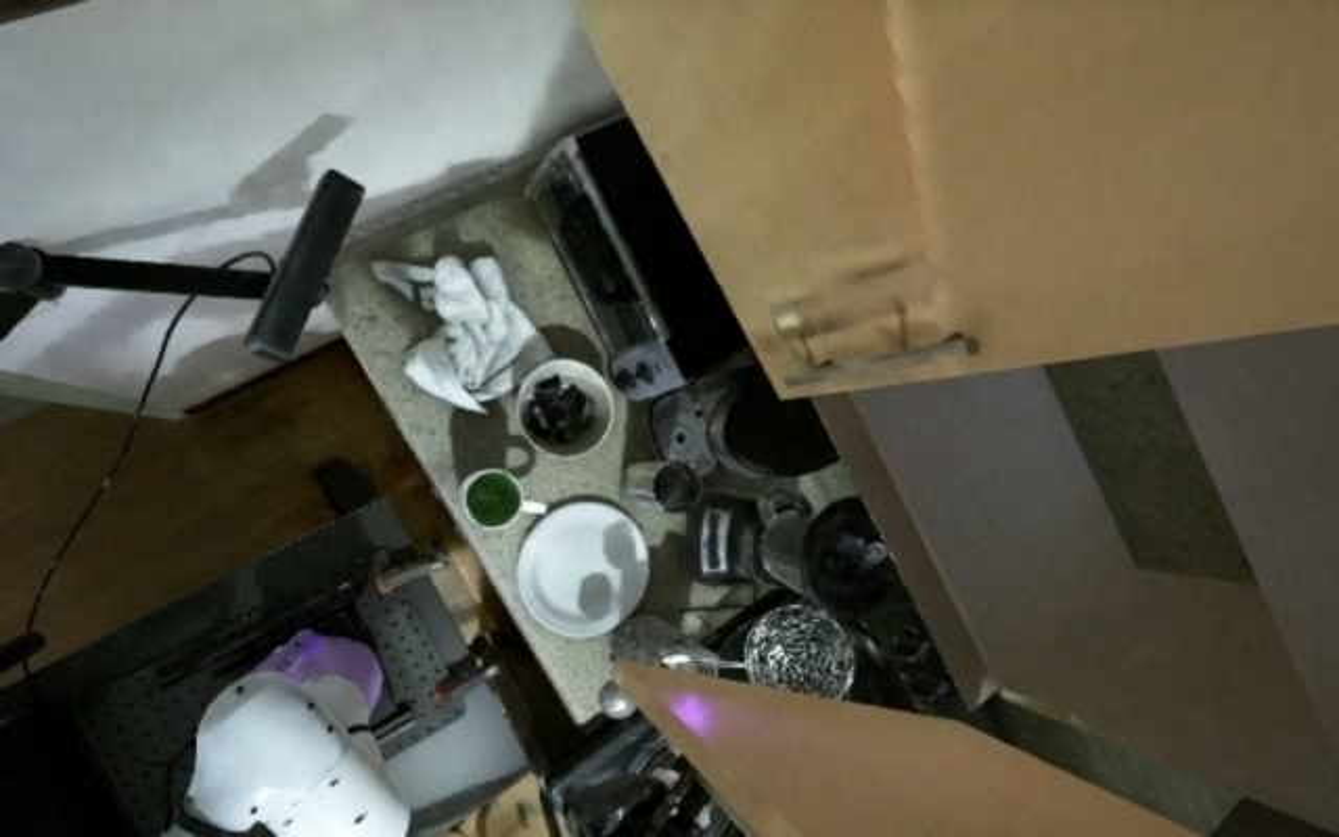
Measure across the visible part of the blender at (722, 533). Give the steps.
Physical size ~ 16.1 cm
Endpoints: (721, 489), (724, 585)
Apparent size = sqrt((724 - 721)**2 + (585 - 489)**2) = 96 px
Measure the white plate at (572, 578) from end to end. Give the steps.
Physical size ~ 22.3 cm
Endpoints: (582, 502), (582, 638)
Apparent size = 638 - 502 = 136 px
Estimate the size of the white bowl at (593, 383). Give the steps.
Physical size ~ 15.8 cm
Endpoints: (564, 359), (564, 458)
Apparent size = 458 - 359 = 99 px
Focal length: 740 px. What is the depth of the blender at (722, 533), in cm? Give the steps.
Depth = focal length * physical size / apparent size = 740 * 16.1 / 96 = 124.1 cm
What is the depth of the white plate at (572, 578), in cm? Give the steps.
Depth = focal length * physical size / apparent size = 740 * 22.3 / 136 = 121.3 cm
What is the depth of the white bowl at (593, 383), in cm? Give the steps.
Depth = focal length * physical size / apparent size = 740 * 15.8 / 99 = 118.1 cm
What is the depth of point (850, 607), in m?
1.024
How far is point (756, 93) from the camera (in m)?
0.525
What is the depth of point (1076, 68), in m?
0.334
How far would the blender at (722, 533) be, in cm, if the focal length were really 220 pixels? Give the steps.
Depth = focal length * physical size / apparent size = 220 * 16.1 / 96 = 36.9 cm
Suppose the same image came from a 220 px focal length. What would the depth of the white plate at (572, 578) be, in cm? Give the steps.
Depth = focal length * physical size / apparent size = 220 * 22.3 / 136 = 36.1 cm
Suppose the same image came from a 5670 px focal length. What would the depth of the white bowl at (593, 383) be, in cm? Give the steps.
Depth = focal length * physical size / apparent size = 5670 * 15.8 / 99 = 904.9 cm
